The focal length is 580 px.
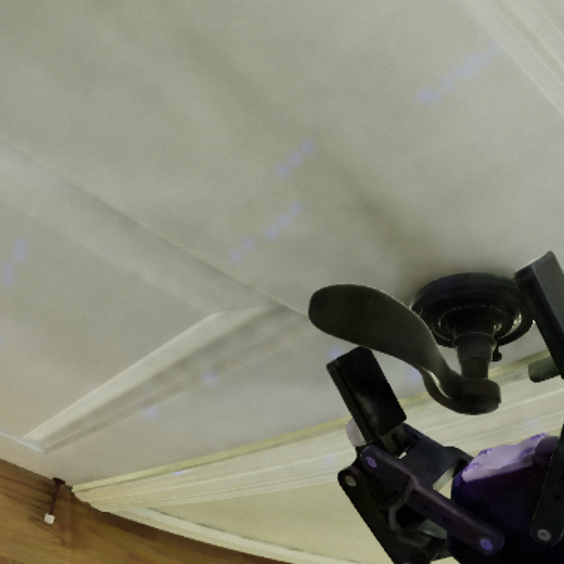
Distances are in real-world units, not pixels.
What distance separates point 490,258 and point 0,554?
95.6 centimetres

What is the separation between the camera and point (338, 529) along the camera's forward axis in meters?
0.799

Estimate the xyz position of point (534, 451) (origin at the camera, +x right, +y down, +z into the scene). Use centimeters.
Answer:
(8.5, 6.0, 17.9)

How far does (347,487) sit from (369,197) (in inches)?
4.90

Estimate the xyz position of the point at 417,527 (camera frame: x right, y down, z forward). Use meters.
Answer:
(0.056, 0.109, 0.233)

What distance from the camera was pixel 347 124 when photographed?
0.197m

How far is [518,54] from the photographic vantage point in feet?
0.525

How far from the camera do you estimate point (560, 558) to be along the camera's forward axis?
0.577 ft

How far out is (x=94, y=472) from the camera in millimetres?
786

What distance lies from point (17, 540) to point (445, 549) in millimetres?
897

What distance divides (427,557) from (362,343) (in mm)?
101

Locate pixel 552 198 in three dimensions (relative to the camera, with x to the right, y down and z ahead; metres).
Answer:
(0.105, -0.033, 0.206)

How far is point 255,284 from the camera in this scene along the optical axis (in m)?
0.293

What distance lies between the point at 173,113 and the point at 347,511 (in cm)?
60.3

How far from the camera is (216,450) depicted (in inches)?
21.96

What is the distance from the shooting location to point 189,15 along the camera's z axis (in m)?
0.171

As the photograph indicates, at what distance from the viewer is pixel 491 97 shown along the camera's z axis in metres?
0.174
